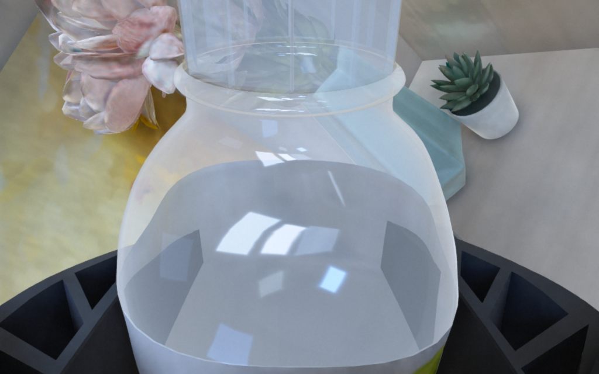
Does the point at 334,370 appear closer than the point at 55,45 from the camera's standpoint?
Yes

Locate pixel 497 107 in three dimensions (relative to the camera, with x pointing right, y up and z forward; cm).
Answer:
(19.2, 7.7, 43.0)

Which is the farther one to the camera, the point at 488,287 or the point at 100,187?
the point at 100,187

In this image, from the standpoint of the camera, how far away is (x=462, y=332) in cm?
8.0

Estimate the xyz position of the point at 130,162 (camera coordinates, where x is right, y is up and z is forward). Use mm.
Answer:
(-141, 21, 369)

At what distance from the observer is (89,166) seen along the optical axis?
0.357 m

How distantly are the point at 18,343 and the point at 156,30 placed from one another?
0.211 meters

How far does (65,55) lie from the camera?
0.920 ft

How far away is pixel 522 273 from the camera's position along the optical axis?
88 millimetres

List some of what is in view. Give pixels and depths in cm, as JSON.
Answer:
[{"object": "small potted succulent", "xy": [476, 104], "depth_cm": 43.4}]

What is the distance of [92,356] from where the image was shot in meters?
0.071

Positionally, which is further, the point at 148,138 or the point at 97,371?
the point at 148,138

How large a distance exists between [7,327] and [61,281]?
0.50 inches

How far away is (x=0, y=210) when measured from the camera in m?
0.336

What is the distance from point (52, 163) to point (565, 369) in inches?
14.36

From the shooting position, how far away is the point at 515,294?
3.50 inches

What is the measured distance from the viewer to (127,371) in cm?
8.5

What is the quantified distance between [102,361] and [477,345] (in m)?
0.063
